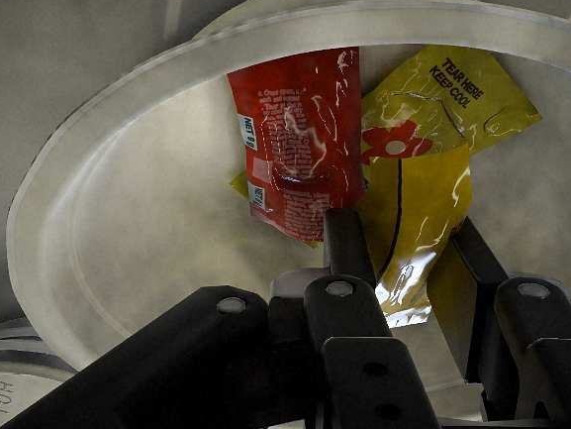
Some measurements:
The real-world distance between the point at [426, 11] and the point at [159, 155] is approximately 4.2 in.
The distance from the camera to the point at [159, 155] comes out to 8.0 in.
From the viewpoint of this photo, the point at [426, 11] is 4.4 in away.
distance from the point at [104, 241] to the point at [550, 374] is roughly 4.6 in
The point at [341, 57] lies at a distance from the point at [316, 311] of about 3.1 in.
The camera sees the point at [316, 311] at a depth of 4.7 in.
